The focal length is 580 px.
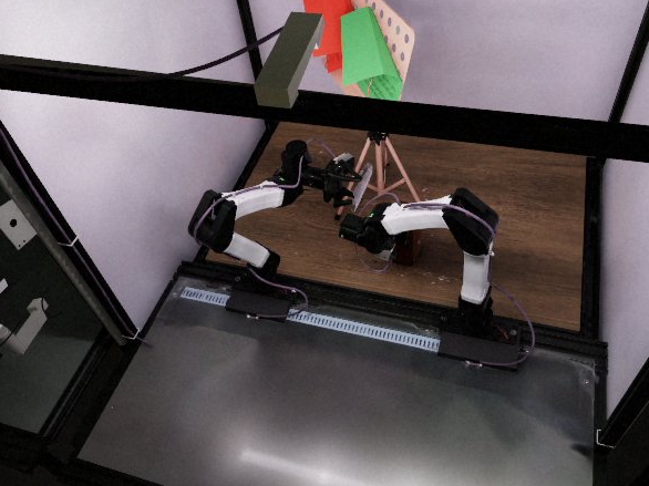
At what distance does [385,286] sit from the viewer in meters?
1.67

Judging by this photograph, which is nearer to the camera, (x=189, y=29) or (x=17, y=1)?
(x=17, y=1)

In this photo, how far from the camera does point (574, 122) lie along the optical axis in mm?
651

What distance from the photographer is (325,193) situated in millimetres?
1532

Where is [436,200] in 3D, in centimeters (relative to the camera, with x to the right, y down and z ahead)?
(24.9, -9.3, 127.6)

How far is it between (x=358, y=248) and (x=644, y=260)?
0.78m

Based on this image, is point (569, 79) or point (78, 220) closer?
point (78, 220)

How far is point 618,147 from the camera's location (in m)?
0.65

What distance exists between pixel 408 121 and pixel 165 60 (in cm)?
107.0

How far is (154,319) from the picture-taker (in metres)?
1.68

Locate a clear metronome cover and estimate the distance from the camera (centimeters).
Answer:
(362, 184), 149.8 centimeters

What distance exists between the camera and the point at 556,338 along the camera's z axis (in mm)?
1517

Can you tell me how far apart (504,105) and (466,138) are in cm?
133.6

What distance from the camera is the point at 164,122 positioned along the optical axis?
159.8 centimetres

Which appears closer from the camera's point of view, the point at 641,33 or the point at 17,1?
the point at 17,1

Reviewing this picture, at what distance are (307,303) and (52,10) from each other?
3.004ft

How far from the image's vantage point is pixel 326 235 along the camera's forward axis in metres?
1.82

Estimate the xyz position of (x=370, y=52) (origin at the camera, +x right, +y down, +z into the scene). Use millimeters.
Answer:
(107, -442, 1333)
